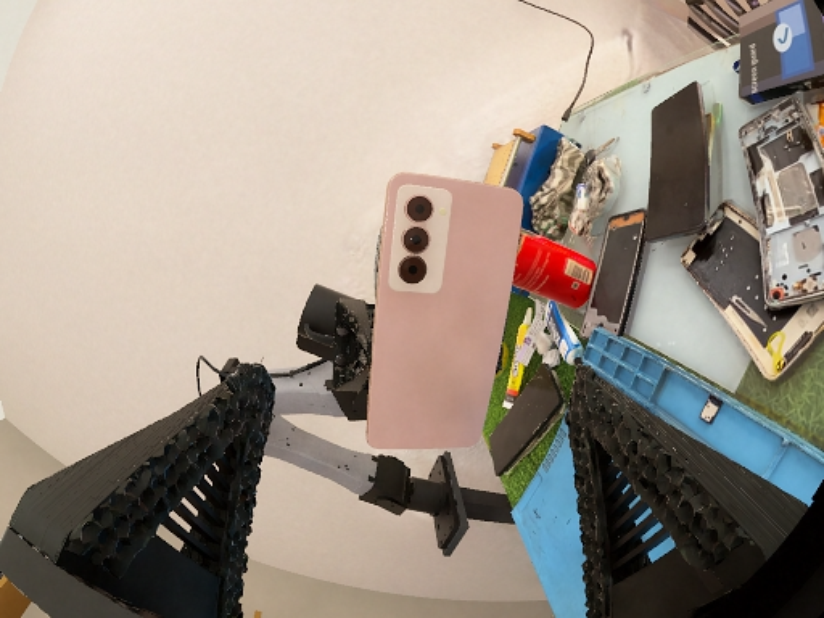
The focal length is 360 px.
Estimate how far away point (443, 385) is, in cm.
20.4
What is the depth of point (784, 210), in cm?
14.5
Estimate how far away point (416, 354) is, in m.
0.20
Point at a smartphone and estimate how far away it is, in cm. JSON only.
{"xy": [436, 324], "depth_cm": 19.3}
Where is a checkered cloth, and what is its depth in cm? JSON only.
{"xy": [547, 200], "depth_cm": 50.0}
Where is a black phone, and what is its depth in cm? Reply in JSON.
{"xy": [688, 211], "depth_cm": 23.3}
